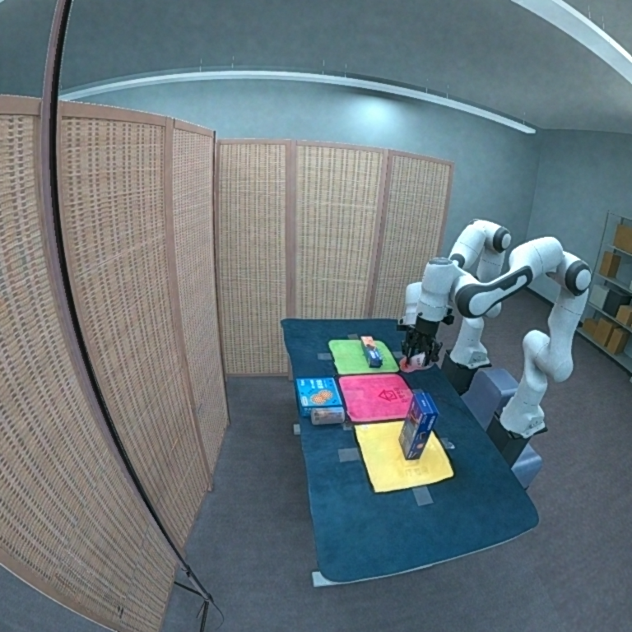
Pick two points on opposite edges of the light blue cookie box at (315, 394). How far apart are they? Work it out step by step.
Actual size ~ 15.5 cm
Edge pixels: (298, 398), (338, 391)
Size in the image = sqrt((338 - 298)**2 + (398 - 391)**2) = 41 px
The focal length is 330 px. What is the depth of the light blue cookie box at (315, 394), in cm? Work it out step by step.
Distance = focal length * actual size / size in the image = 330 * 15.5 / 41 = 124.8 cm
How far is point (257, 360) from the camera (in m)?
2.378
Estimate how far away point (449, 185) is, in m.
1.922
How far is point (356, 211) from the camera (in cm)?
191.1
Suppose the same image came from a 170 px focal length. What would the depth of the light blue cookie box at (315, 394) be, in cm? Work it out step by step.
Distance = focal length * actual size / size in the image = 170 * 15.5 / 41 = 64.3 cm
